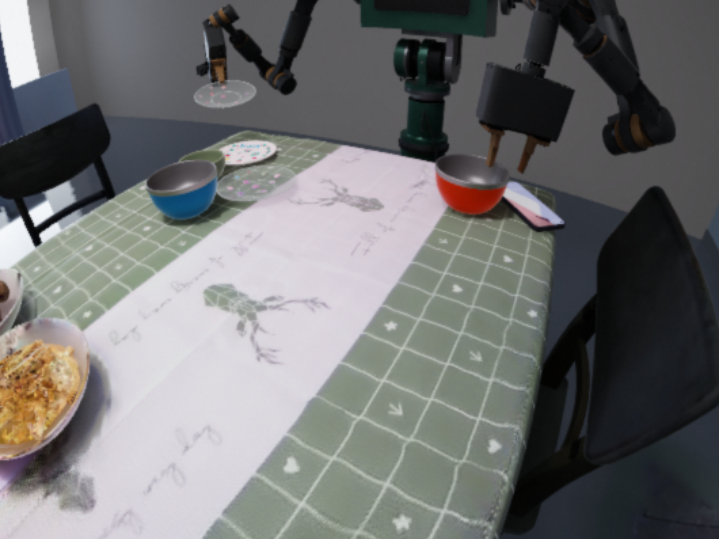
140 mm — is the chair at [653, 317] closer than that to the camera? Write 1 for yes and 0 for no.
0
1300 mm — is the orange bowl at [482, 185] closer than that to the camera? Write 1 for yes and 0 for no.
1
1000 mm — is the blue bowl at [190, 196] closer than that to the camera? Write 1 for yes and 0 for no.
1
